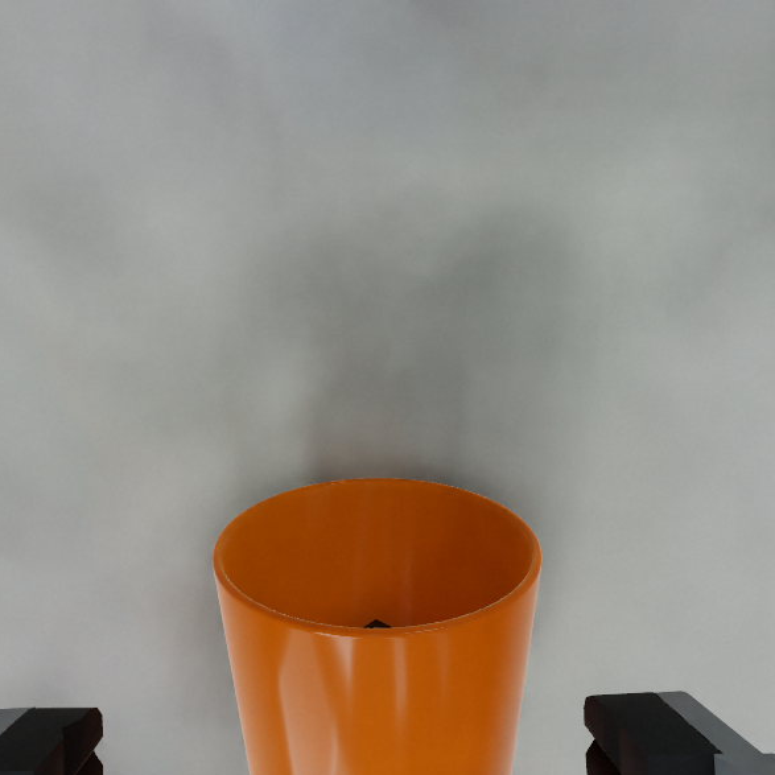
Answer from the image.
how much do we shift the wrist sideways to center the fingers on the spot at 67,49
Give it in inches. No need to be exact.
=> Left by 3 in
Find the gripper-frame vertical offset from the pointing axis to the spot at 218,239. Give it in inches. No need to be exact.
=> Up by 4 in
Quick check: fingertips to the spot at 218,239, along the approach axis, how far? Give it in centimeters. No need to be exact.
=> Around 4 cm
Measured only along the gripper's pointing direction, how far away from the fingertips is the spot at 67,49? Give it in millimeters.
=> Around 36 mm
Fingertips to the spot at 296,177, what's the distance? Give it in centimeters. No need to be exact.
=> Around 12 cm
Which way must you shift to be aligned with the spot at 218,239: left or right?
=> Left
